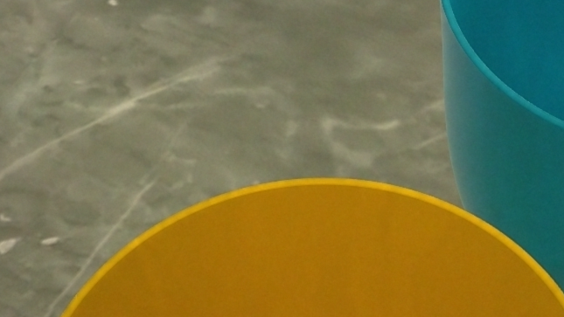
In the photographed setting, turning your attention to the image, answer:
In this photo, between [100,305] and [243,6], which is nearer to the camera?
[100,305]

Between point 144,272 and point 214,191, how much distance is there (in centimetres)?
20.9

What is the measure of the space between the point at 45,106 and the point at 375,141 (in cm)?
10.8

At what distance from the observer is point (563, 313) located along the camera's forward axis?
20.4 cm

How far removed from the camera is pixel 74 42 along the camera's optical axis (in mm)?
473

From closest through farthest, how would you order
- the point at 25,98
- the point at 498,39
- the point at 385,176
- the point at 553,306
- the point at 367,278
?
1. the point at 553,306
2. the point at 367,278
3. the point at 498,39
4. the point at 385,176
5. the point at 25,98

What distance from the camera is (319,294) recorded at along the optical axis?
24.4 cm

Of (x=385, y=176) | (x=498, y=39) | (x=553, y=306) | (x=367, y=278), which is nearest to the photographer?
(x=553, y=306)

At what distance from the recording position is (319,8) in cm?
47.4

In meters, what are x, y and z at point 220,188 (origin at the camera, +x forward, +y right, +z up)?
(0.431, -0.019, -0.009)

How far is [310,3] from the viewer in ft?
1.56

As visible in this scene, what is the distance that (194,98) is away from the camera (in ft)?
1.49

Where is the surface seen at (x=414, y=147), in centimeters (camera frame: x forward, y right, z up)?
(43.4, 4.1, 0.4)

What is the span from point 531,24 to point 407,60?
6.15 inches

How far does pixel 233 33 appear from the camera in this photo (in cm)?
47.0

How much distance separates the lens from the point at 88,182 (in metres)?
0.44

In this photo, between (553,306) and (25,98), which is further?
(25,98)

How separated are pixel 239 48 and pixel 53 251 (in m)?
0.10

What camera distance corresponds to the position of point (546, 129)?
0.745ft

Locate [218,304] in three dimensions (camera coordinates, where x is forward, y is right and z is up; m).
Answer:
(0.239, -0.011, -0.025)

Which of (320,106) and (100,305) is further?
(320,106)

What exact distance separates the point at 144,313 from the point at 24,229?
20.7 centimetres
